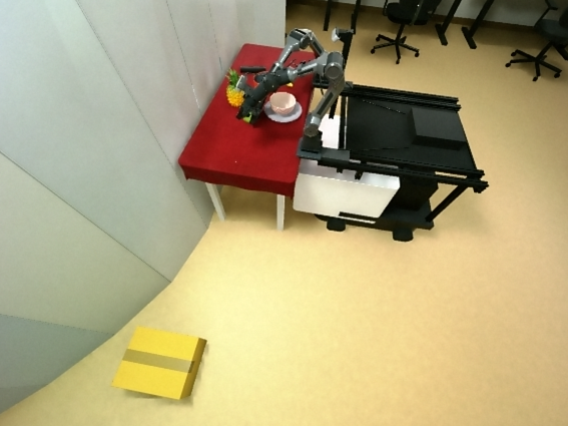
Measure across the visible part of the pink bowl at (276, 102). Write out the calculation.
Actual size ~ 14.3 cm
Opposite edges: (270, 103), (295, 103)
Size in the image = 295 - 270 = 25 px
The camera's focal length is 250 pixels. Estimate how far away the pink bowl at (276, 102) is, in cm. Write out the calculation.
Depth = focal length * actual size / size in the image = 250 * 14.3 / 25 = 143.0 cm
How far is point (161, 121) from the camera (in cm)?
112.4
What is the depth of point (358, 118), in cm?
150.4
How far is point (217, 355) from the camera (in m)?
1.455
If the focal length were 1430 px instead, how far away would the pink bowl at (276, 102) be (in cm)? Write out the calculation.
Depth = focal length * actual size / size in the image = 1430 * 14.3 / 25 = 818.0 cm
